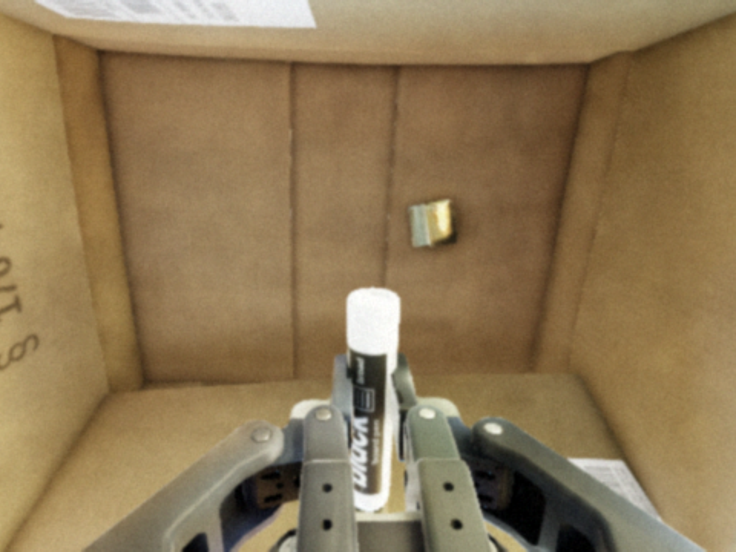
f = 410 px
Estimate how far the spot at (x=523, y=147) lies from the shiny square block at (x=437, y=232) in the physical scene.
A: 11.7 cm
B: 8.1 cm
A: 11.7 cm
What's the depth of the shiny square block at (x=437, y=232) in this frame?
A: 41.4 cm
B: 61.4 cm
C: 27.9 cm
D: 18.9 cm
A: 41.4 cm
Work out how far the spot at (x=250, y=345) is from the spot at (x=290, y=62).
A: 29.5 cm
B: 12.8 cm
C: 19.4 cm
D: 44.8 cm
A: 29.5 cm
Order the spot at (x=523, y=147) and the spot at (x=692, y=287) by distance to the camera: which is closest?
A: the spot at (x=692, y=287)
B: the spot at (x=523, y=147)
A: the spot at (x=692, y=287)
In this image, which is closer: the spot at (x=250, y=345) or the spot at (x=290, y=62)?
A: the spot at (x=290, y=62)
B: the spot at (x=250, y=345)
A: the spot at (x=290, y=62)
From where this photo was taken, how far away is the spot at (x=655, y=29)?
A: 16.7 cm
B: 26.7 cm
B: 26.7 cm
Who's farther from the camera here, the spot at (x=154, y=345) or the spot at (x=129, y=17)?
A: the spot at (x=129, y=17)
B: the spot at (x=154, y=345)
B: the spot at (x=154, y=345)
